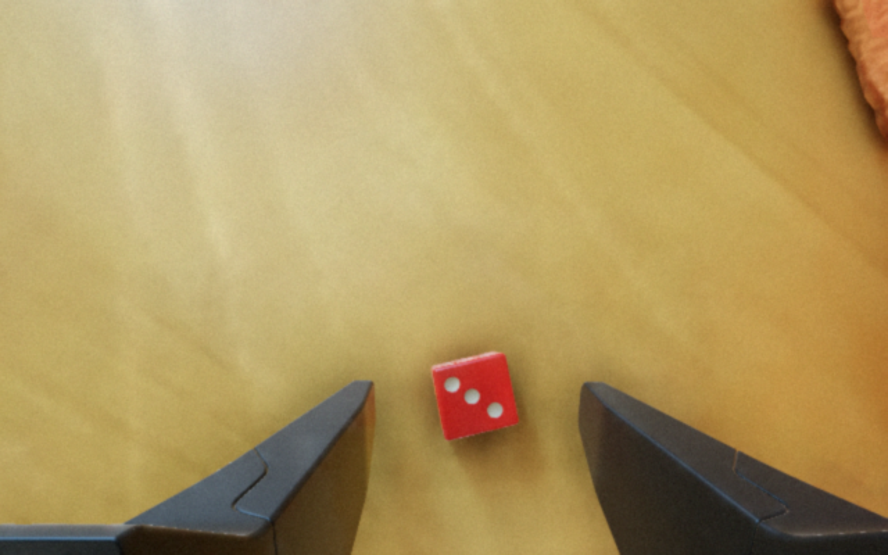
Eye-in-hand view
(1) How far must the end effector move forward until its tips are level with point (873, 35)? Answer in cm.
Solution: 4.2 cm
(2) How far do the arm's fingertips sit from point (885, 113)? Answer in cm.
Solution: 12.2 cm
(3) quick one: wrist camera frame, up or down for the fingers to point at point (873, 35)
Solution: Up
(4) fingertips to point (858, 27), full move in tool frame pls
Answer in cm.
Solution: 9.6 cm to the right, 7.8 cm up, 4.4 cm forward
(5) Left or right of the gripper: point (873, 35)?
Solution: Right
